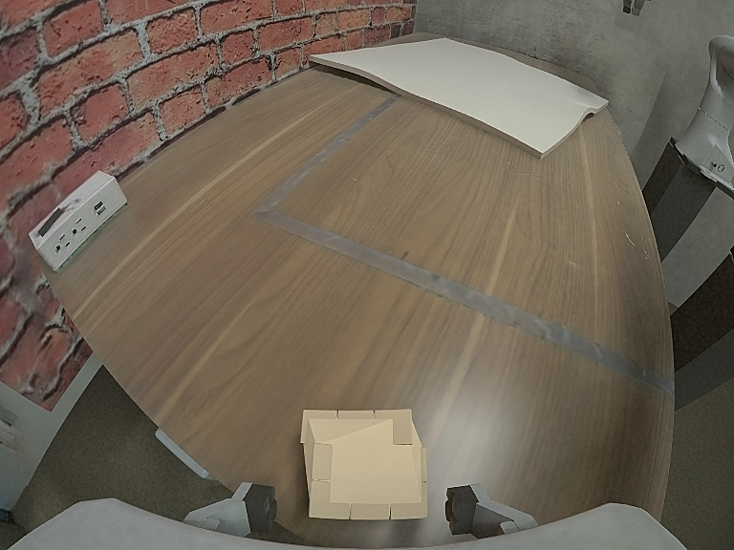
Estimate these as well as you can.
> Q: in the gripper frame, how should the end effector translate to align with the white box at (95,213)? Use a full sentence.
The end effector points straight at the white box after shifting 0.342 m to the left and 0.190 m up.
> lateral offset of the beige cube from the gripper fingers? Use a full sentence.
Taken left-right from the claw, the beige cube is located 0.013 m to the right.
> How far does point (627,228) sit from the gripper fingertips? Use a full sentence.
The separation between the fingertips and point (627,228) measures 0.435 m.
